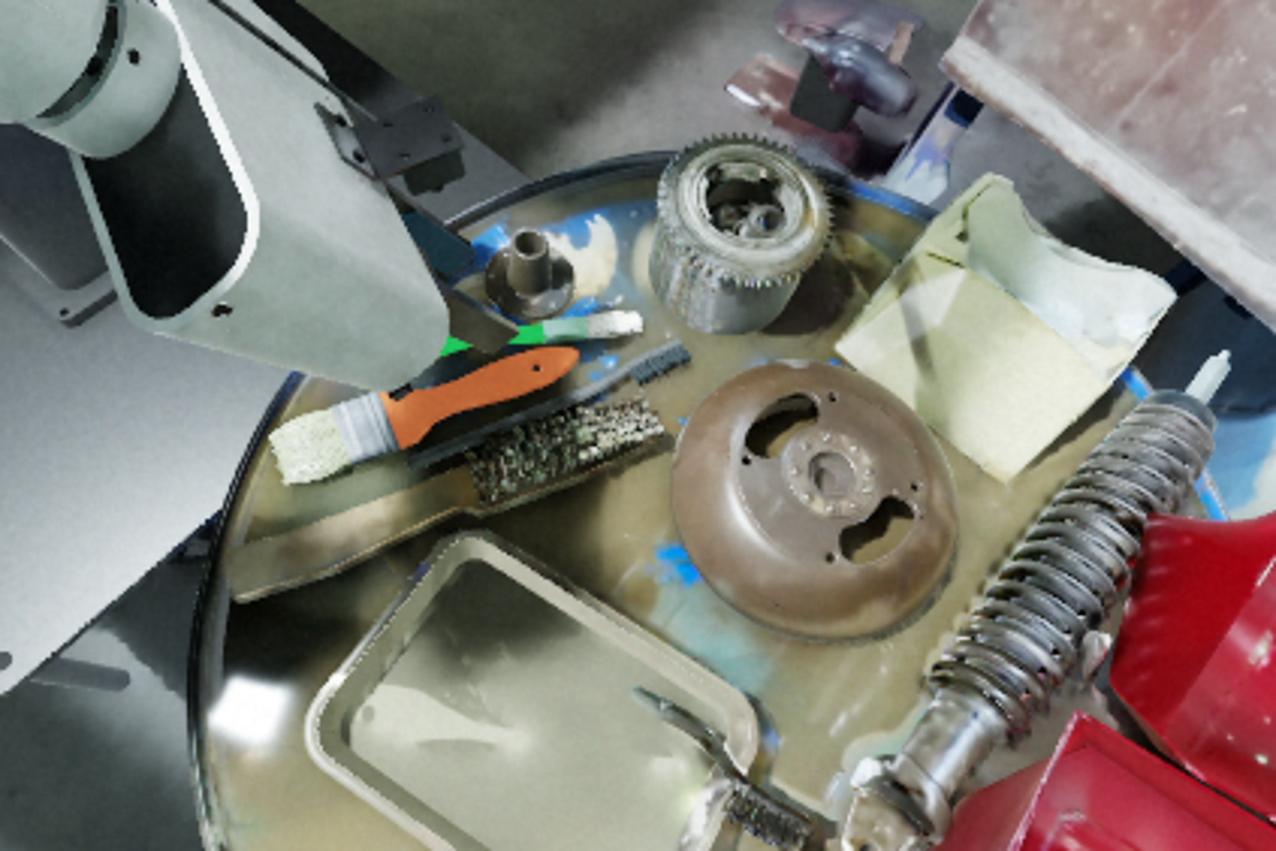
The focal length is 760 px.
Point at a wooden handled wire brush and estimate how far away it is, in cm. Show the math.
Position in the image: (565, 439)
Opposite edges: (223, 576), (652, 416)
Size in pixels = sqrt((652 - 223)^2 + (576 - 416)^2) = 458 px
Actual size ≈ 22.5 cm
Depth = focal length * actual size / size in pixels = 760 * 22.5 / 458 = 37.3 cm
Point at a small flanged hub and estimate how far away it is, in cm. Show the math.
Position in the image: (526, 288)
Opposite edges: (499, 250), (559, 310)
Size in pixels = sqrt((559 - 499)^2 + (310 - 250)^2) = 85 px
Actual size ≈ 5.4 cm
Depth = focal length * actual size / size in pixels = 760 * 5.4 / 85 = 48.3 cm
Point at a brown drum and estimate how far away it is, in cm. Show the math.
Position in the image: (734, 505)
Opposite edges: (707, 395), (919, 607)
Size in pixels = sqrt((919 - 707)^2 + (607 - 395)^2) = 300 px
Actual size ≈ 15.7 cm
Depth = focal length * actual size / size in pixels = 760 * 15.7 / 300 = 39.8 cm
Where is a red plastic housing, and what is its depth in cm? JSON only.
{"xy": [1271, 695], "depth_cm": 34.5}
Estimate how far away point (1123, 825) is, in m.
0.354
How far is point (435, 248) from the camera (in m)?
0.376
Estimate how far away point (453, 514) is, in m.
0.396
